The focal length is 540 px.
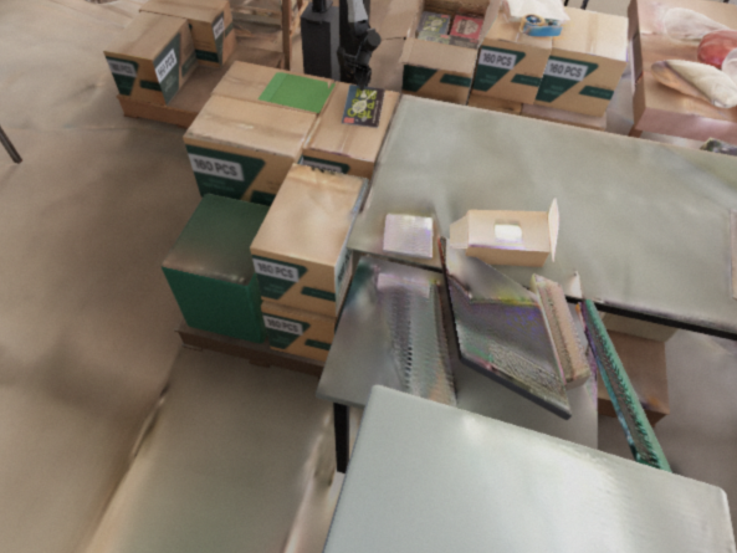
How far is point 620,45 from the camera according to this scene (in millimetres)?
2603

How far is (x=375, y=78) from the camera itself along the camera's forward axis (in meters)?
3.62

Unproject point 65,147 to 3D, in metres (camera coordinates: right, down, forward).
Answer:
(-1.714, -0.729, 3.113)

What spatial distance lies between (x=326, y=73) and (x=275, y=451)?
1.75 metres

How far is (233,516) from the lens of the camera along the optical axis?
6.363 feet

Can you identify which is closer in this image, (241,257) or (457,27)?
(241,257)

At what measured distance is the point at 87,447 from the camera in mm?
2076

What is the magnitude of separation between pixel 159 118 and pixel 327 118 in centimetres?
156.9

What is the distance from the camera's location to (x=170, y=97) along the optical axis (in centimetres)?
317.3

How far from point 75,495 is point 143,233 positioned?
1286 mm

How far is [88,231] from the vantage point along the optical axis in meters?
2.74

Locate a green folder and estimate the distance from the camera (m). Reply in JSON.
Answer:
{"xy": [298, 92], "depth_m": 2.228}

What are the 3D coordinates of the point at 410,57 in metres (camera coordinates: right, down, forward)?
(0.196, -1.007, 2.527)

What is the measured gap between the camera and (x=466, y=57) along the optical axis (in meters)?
2.53

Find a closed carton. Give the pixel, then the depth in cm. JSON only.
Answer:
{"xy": [585, 46], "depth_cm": 258.5}

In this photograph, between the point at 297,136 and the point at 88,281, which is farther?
the point at 88,281

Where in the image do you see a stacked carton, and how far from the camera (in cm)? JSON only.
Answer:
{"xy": [317, 221], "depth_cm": 181.7}

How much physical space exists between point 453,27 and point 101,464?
100.90 inches

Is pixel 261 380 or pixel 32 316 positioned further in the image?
pixel 32 316

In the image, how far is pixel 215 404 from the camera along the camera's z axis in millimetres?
2201

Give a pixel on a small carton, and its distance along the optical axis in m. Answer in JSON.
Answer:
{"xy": [522, 236], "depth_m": 1.683}
